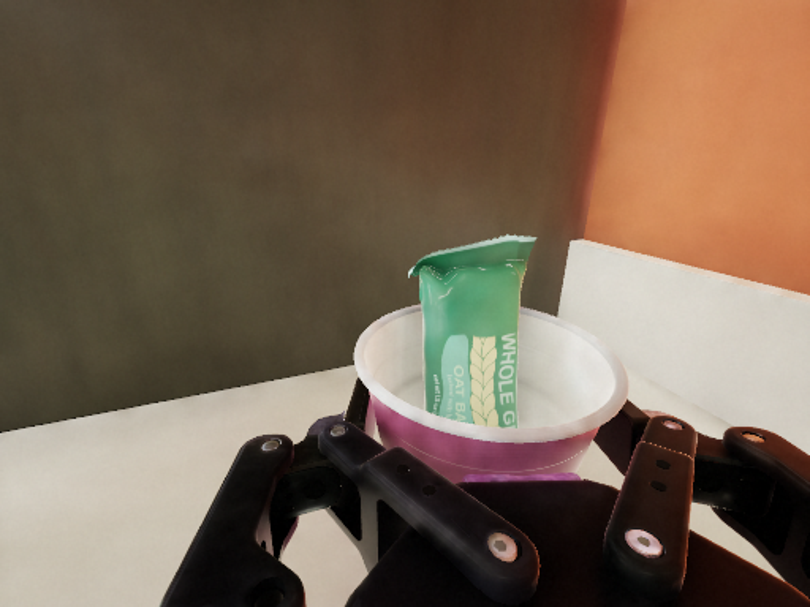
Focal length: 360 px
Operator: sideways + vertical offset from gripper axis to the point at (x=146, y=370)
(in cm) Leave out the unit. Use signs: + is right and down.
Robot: (-22.9, 4.2)
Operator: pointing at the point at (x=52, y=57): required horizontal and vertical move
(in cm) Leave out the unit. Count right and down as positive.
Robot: (-22.9, -16.2)
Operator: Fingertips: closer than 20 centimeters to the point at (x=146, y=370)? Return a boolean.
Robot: false
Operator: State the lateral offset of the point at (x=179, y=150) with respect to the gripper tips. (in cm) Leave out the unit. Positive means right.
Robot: -17.9
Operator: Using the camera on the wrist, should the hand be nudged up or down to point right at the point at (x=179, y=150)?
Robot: up
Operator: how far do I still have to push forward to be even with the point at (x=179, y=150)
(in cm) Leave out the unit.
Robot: 10.5
